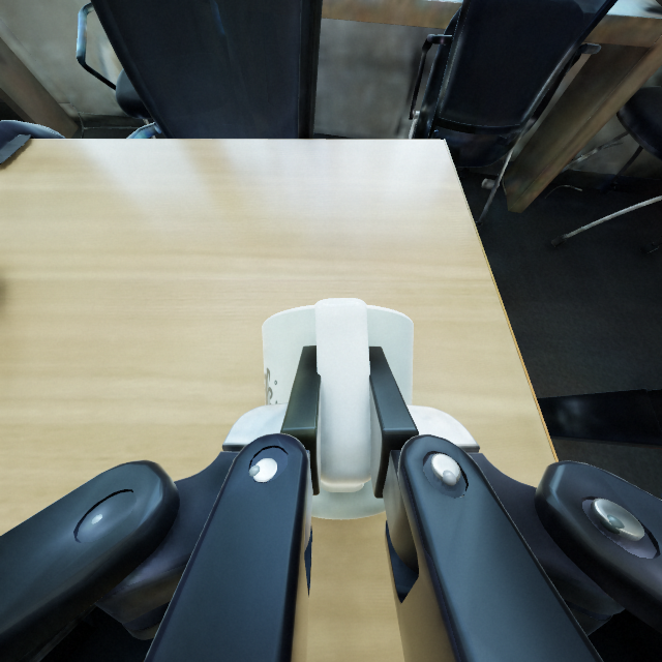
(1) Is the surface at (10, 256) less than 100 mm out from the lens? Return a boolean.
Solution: false
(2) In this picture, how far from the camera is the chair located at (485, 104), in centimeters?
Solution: Roughly 78 cm.
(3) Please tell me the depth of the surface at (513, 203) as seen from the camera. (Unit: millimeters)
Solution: It's 1252 mm away.
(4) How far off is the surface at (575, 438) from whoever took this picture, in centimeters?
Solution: Its depth is about 40 cm.
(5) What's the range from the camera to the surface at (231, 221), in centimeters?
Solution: Looks like 25 cm.
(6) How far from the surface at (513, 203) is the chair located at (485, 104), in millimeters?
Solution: roughly 699 mm
